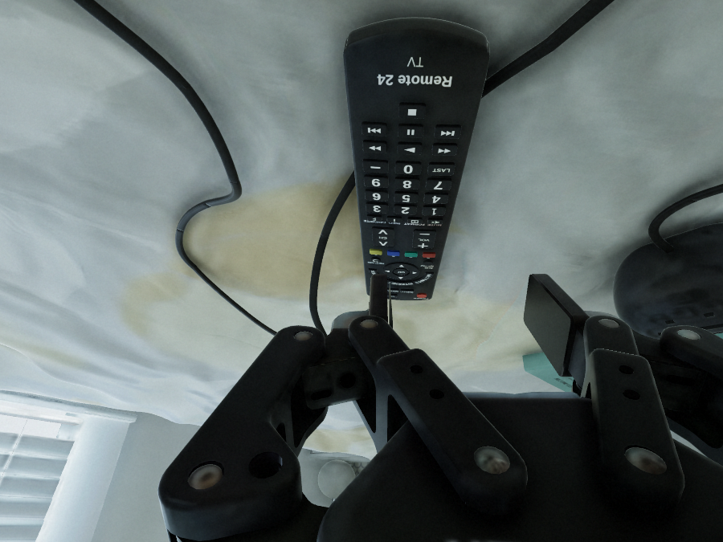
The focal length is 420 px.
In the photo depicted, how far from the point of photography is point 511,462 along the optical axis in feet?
0.228

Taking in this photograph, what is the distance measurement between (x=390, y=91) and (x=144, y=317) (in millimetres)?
381

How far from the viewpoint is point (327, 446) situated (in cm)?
101.5

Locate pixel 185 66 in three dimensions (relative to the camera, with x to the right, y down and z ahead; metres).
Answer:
(-0.071, -0.084, 0.172)

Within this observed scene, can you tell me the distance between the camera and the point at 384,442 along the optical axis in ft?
0.344

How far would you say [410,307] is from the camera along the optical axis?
1.211 feet

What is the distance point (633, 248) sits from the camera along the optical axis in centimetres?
26.6

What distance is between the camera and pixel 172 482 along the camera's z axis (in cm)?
7.3

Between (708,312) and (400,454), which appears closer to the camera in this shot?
(400,454)

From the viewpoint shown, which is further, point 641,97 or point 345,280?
point 345,280

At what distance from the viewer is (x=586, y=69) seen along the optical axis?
15.4cm

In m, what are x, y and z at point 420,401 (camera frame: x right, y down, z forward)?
(0.012, 0.026, 0.084)

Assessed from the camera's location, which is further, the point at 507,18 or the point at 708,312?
the point at 708,312

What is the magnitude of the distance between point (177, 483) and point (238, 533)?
0.044 feet

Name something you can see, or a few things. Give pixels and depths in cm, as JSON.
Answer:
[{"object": "black cord", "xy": [92, 6], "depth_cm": 14.0}, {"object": "black remote control", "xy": [416, 68], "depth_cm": 14.2}]

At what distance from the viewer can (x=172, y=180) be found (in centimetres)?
24.7

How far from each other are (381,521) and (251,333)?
0.426 metres

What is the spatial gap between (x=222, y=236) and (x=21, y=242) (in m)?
0.156
